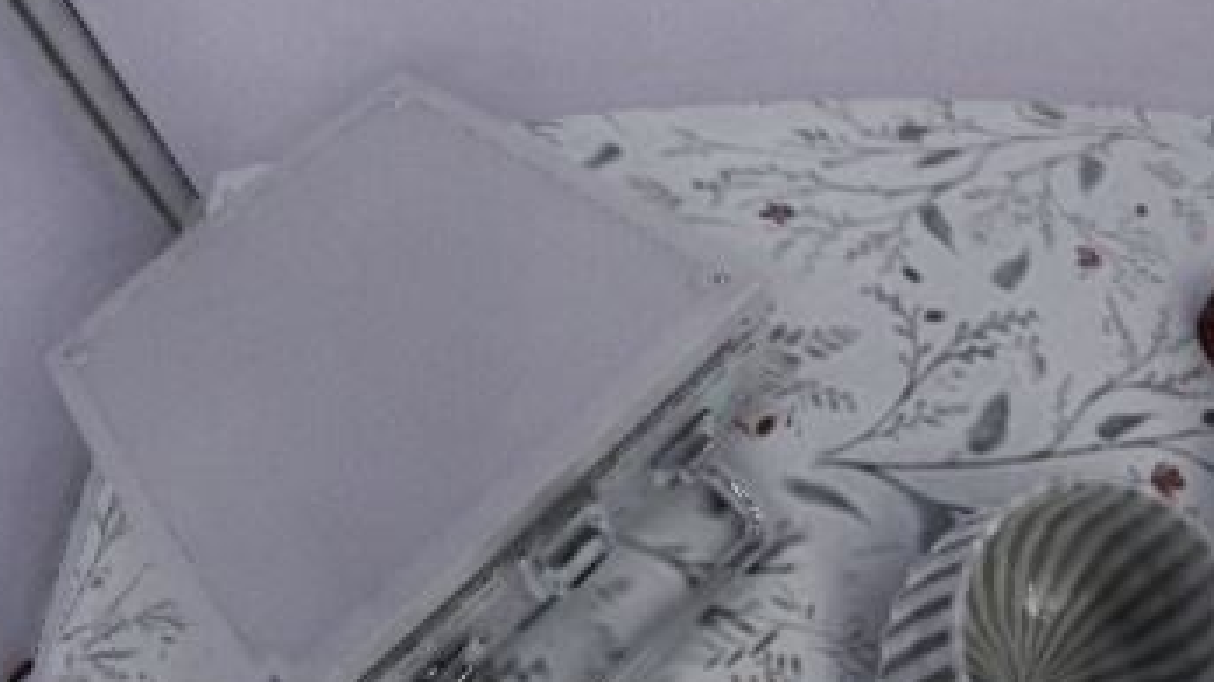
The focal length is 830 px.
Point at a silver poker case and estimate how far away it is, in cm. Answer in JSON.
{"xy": [320, 410], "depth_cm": 25.4}
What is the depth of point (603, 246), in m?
0.261
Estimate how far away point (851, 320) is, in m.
0.300
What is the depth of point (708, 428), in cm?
26.4
